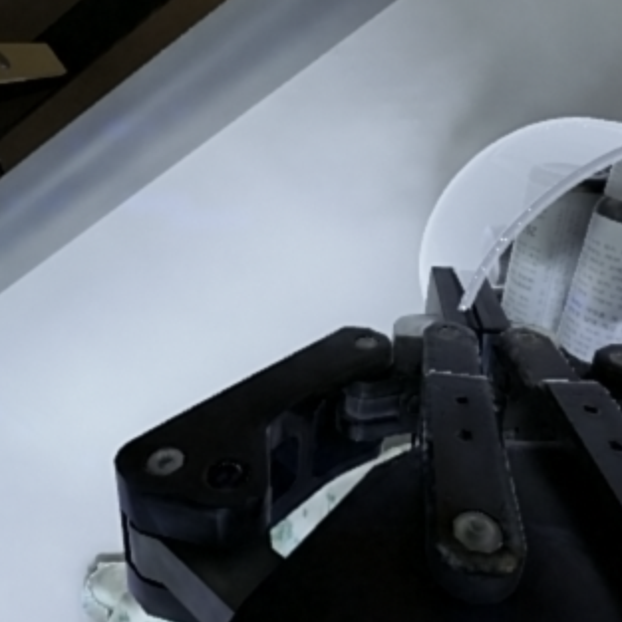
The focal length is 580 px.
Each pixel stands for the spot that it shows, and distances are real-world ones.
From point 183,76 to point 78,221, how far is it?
0.070 meters

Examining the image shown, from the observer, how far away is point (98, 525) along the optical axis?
308mm

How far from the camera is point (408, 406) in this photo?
12.4 cm

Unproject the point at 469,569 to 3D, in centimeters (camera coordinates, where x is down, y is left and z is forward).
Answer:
(2.9, -1.9, 6.7)

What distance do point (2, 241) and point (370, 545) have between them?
21.5cm

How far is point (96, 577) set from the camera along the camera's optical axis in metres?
0.313

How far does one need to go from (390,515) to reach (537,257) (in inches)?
4.16

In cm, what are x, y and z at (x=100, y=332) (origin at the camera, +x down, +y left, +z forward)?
(0.7, 8.8, 25.6)

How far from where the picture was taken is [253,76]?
206 mm

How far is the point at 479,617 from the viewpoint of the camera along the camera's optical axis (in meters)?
0.069

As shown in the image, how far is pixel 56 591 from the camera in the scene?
329mm

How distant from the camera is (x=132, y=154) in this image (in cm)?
22.1

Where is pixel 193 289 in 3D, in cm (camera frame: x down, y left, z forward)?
(-1.1, 4.7, 24.5)

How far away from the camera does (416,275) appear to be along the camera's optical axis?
242 mm

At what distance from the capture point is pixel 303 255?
23.8 centimetres
